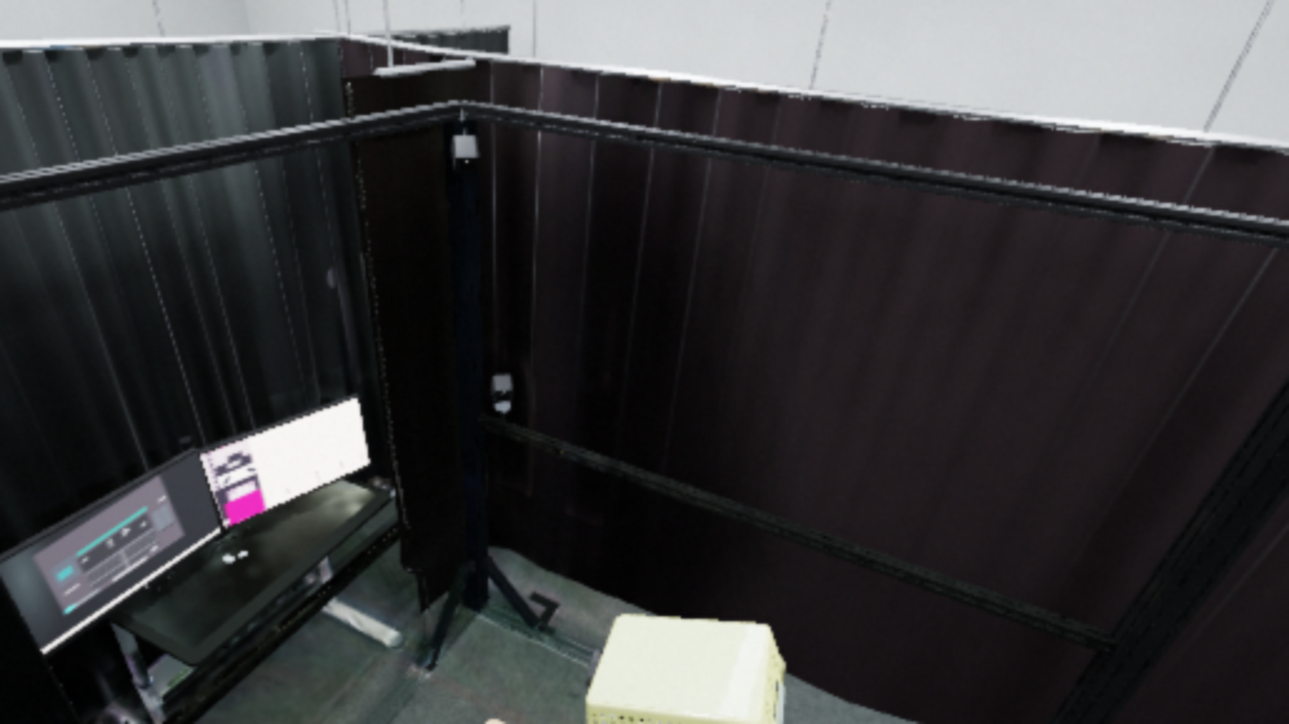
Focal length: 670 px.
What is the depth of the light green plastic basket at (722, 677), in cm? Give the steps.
Real size: about 29.4 cm
Edge pixels: (595, 674), (783, 699)
Size in pixels = sqrt((783 - 595)^2 + (699 - 674)^2) = 190 px
Depth = focal length * real size / size in pixels = 670 * 29.4 / 190 = 103.7 cm
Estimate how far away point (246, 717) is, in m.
2.401
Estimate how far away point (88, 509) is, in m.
1.651
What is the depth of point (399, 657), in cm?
264.7
